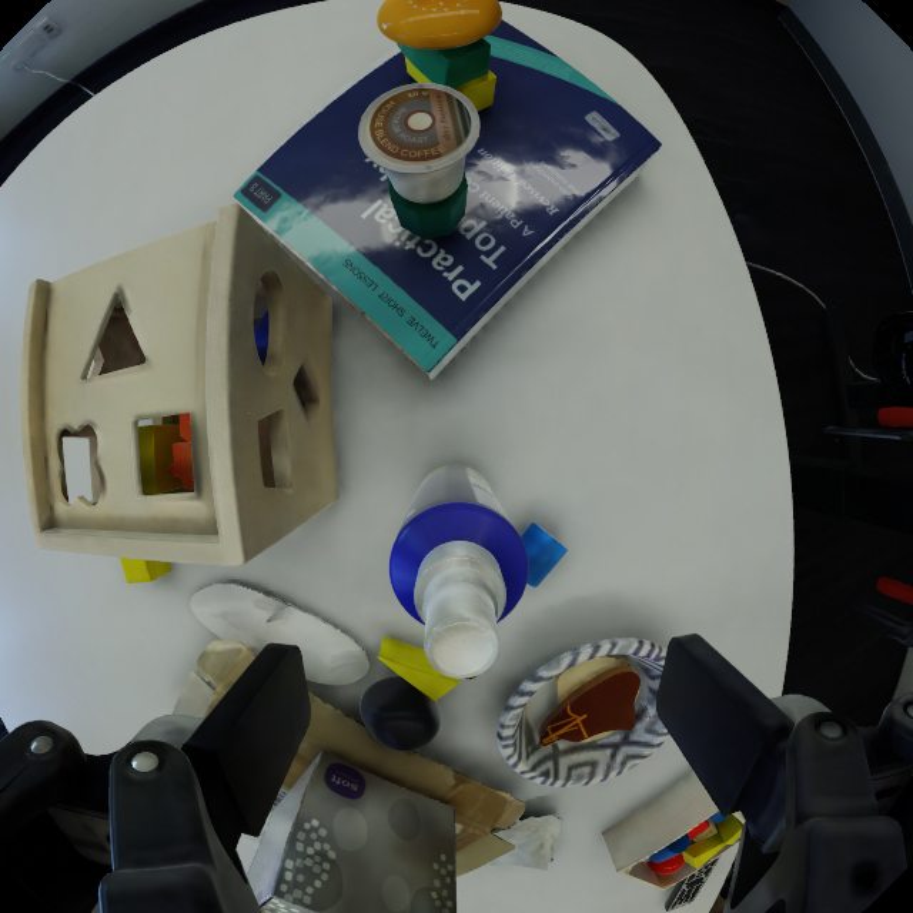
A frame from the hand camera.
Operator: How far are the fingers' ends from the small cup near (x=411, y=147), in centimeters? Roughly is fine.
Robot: 17 centimeters
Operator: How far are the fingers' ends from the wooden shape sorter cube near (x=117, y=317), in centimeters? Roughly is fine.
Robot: 28 centimeters
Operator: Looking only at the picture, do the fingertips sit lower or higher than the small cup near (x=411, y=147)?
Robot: lower
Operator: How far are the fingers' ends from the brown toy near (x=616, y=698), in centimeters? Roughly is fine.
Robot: 26 centimeters
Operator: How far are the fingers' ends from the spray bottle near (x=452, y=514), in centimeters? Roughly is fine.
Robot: 6 centimeters
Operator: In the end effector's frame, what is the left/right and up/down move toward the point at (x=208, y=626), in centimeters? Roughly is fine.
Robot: 21 centimeters to the left, 10 centimeters down
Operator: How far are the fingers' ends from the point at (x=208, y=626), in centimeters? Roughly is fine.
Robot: 30 centimeters
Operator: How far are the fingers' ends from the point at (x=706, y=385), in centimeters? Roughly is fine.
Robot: 28 centimeters
